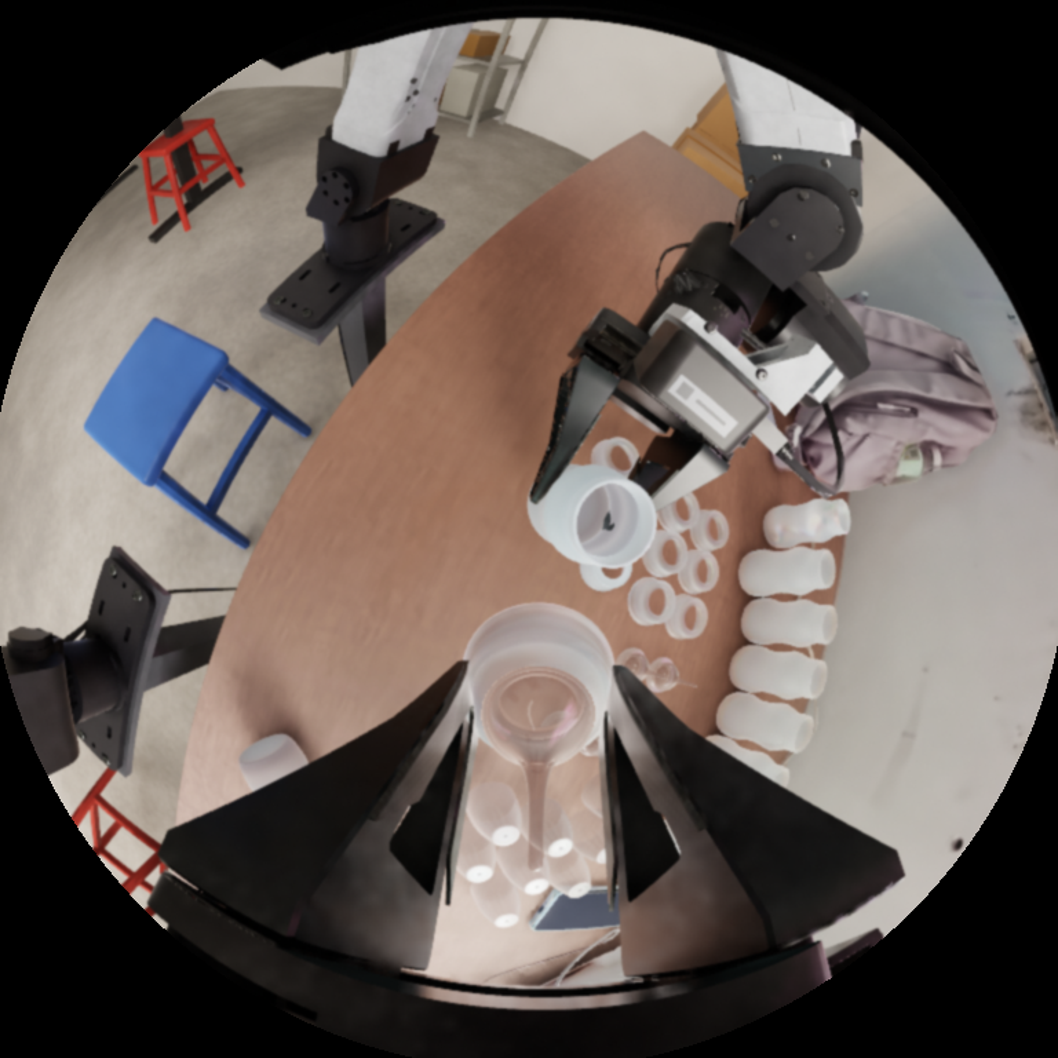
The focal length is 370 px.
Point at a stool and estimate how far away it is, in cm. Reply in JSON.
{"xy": [134, 419], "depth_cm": 38.1}
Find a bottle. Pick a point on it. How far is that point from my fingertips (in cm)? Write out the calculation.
Where the fingertips would meet: pixel (538, 684), depth ≈ 9.2 cm
Bottle: pixel (555, 522), depth ≈ 16.8 cm
Ahead = object depth - fingertip depth = 16.8 - 9.2 = 7.6 cm
Right of the fingertips ≈ 1.0 cm
Down from the fingertips ≈ -4.4 cm
Distance = √(ahead² + right² + down²) = √(7.6² + 1.0² + (-4.4)²) = 8.8 cm
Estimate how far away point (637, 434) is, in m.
0.34
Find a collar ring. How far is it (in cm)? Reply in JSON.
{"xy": [689, 576], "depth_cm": 32.6}
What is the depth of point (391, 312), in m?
1.03
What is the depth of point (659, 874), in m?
0.05
